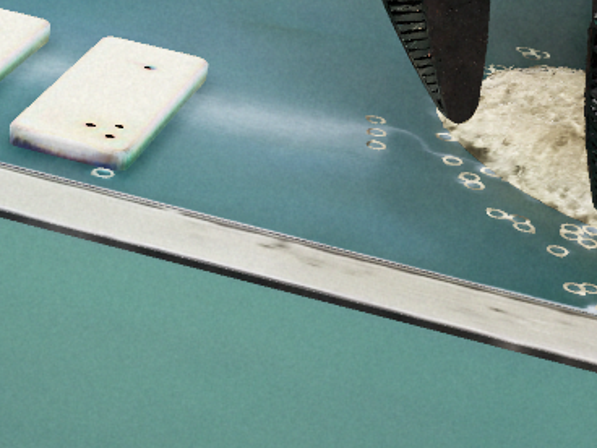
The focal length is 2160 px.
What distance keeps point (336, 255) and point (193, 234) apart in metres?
0.053

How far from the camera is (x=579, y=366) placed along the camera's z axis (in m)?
0.754

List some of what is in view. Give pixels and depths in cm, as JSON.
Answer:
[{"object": "grey rail strip", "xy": [411, 297], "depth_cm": 77.6}, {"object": "cream phone back cover", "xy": [77, 114], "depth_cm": 86.0}]

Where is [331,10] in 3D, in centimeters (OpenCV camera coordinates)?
(1.6, -10.4, 105.1)

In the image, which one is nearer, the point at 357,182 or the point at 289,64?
the point at 357,182

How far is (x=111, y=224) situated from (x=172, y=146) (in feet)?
0.276

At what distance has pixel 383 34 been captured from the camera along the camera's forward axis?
103.1cm

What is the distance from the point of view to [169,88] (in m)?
0.901

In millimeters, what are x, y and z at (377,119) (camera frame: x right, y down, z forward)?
(34, -45, 930)

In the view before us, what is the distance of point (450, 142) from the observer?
0.920 metres

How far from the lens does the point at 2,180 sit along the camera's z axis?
2.657 ft

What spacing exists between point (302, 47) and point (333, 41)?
0.83 inches

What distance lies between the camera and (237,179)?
84.8 cm

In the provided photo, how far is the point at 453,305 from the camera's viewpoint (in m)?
0.776

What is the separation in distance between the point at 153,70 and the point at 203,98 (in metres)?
0.024

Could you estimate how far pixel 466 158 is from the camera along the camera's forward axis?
0.906 metres
